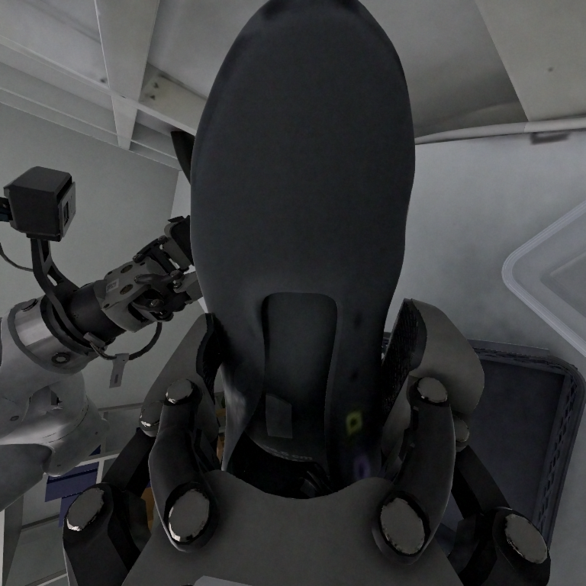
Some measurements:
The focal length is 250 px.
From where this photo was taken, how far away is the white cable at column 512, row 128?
~22.0 cm
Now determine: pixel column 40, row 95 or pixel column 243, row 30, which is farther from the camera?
pixel column 40, row 95
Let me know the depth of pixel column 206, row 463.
~6.9 cm
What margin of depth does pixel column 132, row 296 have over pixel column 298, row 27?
~15.7 cm
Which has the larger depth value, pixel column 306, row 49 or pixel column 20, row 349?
pixel column 20, row 349
